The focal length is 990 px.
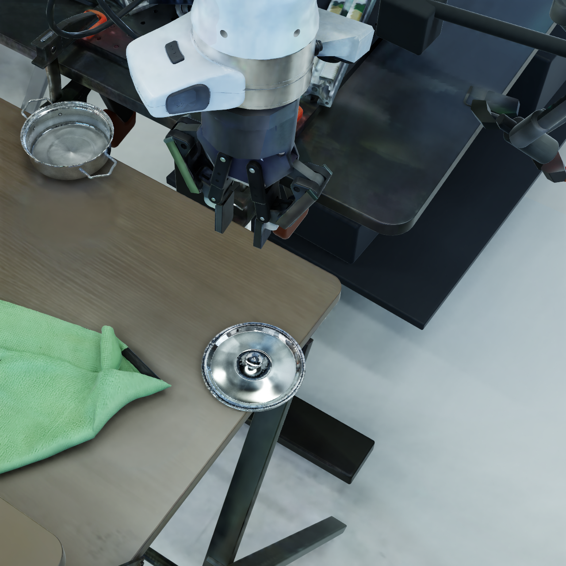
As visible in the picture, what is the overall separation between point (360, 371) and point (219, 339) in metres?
0.858

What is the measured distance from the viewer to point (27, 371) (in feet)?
3.026

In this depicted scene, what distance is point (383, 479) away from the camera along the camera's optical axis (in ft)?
5.421

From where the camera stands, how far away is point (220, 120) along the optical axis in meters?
0.725

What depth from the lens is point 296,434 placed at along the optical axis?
1.628 meters

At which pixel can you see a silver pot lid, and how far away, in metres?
[248,382], 0.927 metres

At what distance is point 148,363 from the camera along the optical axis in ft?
3.080

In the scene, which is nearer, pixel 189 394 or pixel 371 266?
pixel 189 394

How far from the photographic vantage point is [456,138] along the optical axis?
1072mm

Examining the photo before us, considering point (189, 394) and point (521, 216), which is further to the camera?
point (521, 216)

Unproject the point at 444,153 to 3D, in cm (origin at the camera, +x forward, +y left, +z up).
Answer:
(105.8, -17.2, 13.8)

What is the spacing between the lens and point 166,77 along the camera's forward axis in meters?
0.677

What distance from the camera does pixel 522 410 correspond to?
5.731ft

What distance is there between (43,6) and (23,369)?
48.4 centimetres

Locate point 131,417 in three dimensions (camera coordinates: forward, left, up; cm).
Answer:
(90.4, 13.8, -12.2)

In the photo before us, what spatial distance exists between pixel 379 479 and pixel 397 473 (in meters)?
0.033

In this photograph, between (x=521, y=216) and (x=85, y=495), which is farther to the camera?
(x=521, y=216)

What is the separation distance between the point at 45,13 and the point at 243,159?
0.512 m
